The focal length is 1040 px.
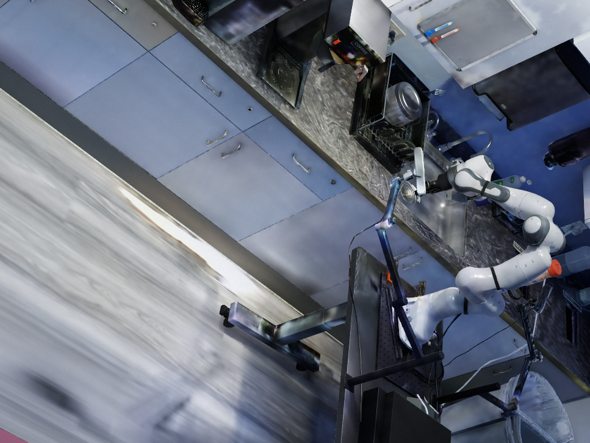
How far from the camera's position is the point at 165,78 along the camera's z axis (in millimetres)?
3861

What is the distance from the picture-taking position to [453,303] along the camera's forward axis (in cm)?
402.4

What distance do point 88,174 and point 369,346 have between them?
133.5 centimetres

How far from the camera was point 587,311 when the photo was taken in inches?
214.02

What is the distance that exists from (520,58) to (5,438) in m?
2.320

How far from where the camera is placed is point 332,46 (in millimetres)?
3683

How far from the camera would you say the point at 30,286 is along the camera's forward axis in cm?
382.1

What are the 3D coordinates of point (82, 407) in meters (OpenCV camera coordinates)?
(-0.785, 0.686, 3.818)

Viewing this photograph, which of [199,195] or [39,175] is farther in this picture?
[199,195]

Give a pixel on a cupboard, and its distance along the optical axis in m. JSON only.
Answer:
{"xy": [38, 21], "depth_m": 3.718}

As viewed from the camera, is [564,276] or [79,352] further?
[564,276]

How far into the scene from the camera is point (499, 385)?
4054 millimetres

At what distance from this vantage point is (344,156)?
4139 mm

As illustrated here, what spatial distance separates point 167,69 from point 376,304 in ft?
4.050

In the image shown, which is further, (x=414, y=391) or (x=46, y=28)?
(x=414, y=391)

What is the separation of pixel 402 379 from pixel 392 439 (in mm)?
414

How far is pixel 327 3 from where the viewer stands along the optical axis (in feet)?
12.581

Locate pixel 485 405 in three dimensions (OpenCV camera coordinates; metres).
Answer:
(0.908, 0.873, 4.927)
